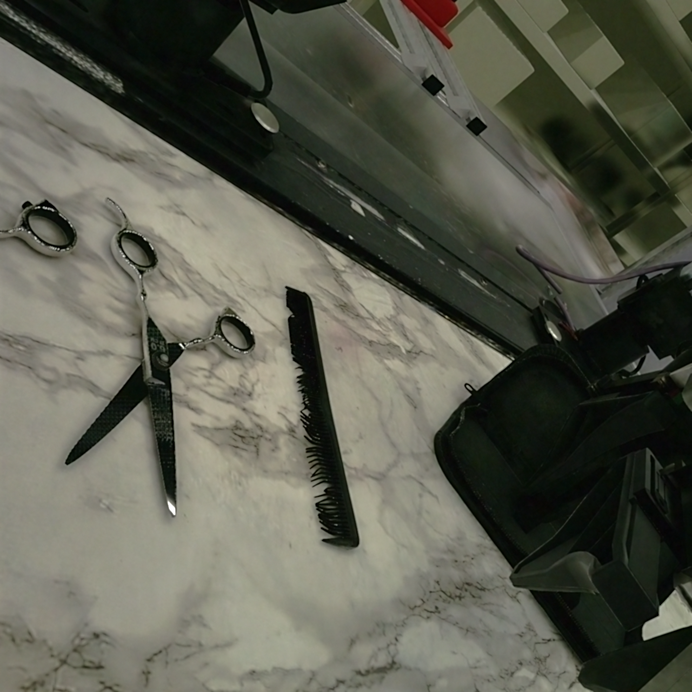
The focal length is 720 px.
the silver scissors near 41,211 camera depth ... 32 centimetres
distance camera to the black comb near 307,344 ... 43 centimetres
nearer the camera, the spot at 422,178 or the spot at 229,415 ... The spot at 229,415
